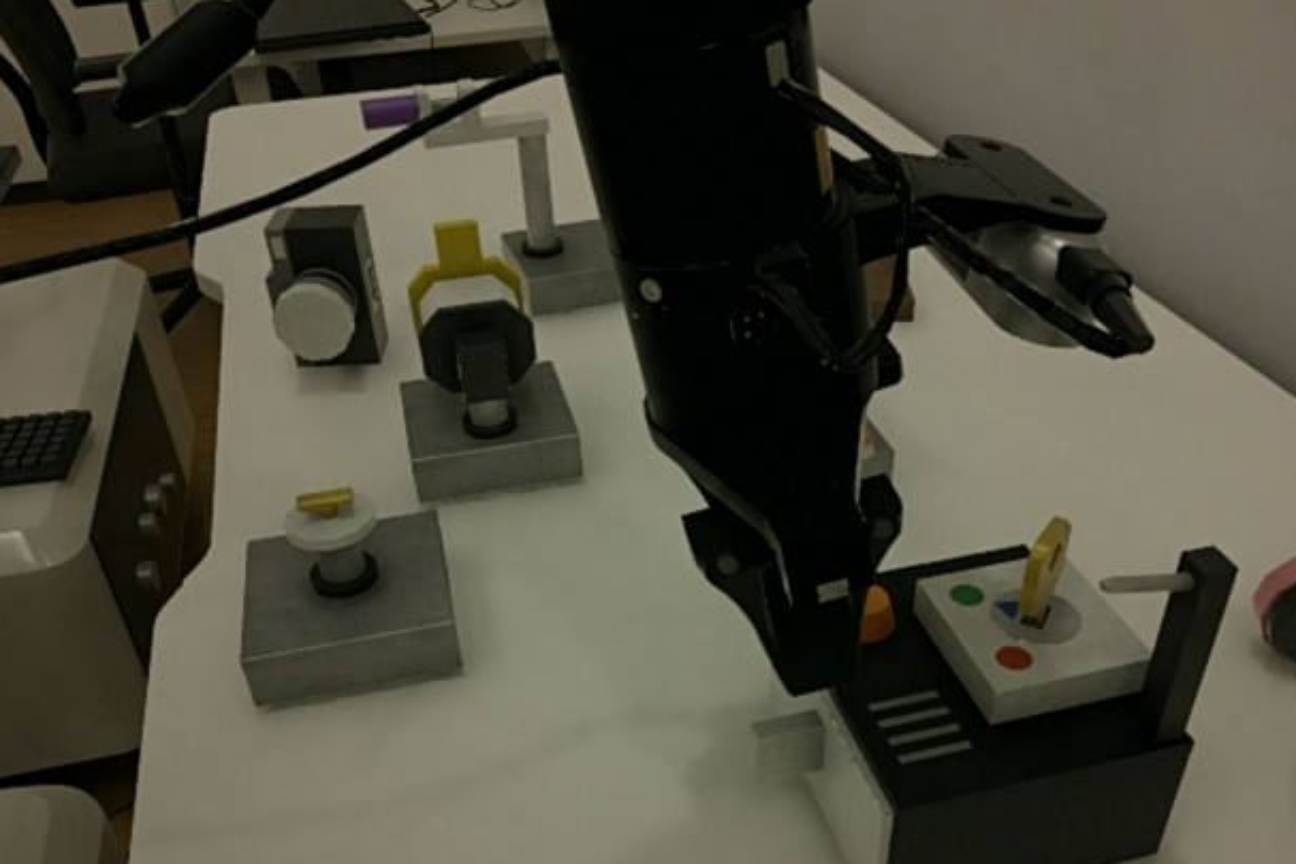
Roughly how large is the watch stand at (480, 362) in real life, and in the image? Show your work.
Real span ≈ 10.9 cm
Edges: (466, 277), (502, 490)
Span in pixels = √((502 - 466)² + (490 - 277)²) = 216 px
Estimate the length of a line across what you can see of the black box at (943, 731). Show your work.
Real span ≈ 14.7 cm
Edges: (756, 778), (1206, 666)
Span in pixels = √((1206 - 756)² + (778 - 666)²) = 464 px
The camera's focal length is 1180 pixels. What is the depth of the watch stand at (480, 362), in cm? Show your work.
Distance from the camera = focal length × real span / span in pixels = 1180 × 10.9 / 216 = 59.5 cm
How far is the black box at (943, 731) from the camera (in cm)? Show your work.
Distance from the camera = focal length × real span / span in pixels = 1180 × 14.7 / 464 = 37.4 cm
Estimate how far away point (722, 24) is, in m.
0.23
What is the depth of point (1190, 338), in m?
0.71
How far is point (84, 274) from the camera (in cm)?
166.0
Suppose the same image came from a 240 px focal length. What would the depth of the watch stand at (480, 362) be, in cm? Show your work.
Distance from the camera = focal length × real span / span in pixels = 240 × 10.9 / 216 = 12.1 cm
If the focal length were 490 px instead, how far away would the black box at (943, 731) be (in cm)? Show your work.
Distance from the camera = focal length × real span / span in pixels = 490 × 14.7 / 464 = 15.5 cm
